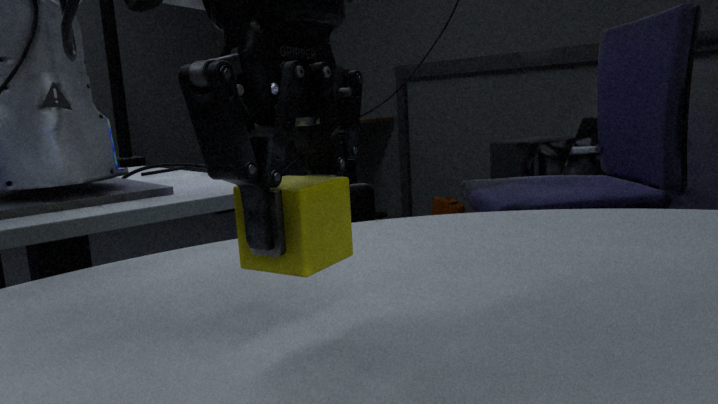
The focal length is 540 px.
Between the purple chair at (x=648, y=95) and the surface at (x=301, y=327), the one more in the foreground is the surface at (x=301, y=327).
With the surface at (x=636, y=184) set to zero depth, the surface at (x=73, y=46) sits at -1.244 meters.
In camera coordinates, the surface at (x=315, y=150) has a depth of 0.331 meters.
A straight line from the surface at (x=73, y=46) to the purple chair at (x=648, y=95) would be 1.576 meters long.
